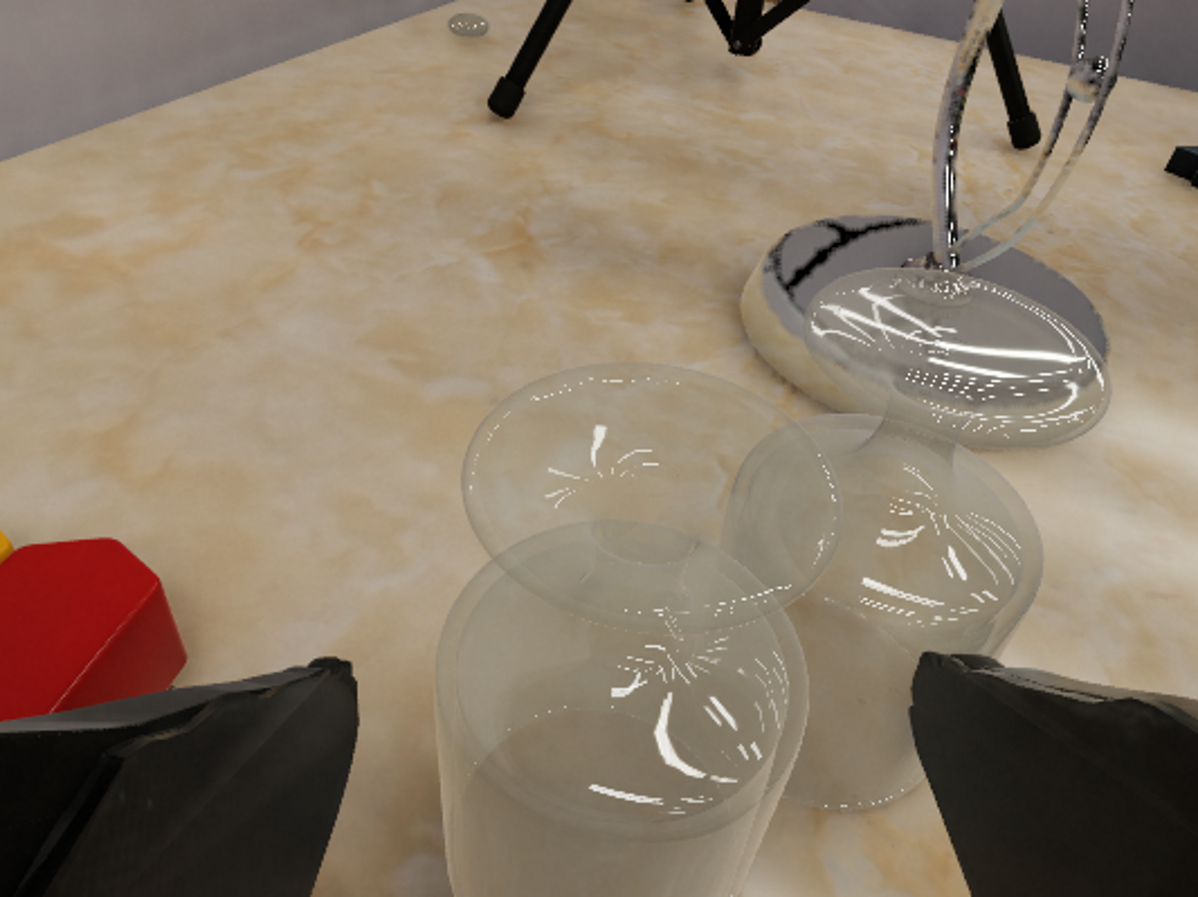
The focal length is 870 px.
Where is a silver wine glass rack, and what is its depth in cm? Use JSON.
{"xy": [1088, 77], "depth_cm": 27.0}
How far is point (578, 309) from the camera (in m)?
0.374
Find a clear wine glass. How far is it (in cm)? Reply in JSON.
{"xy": [650, 621], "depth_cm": 10.8}
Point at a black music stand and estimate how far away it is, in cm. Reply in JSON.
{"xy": [1003, 68], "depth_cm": 54.2}
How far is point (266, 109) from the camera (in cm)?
51.0
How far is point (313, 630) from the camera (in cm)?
23.7
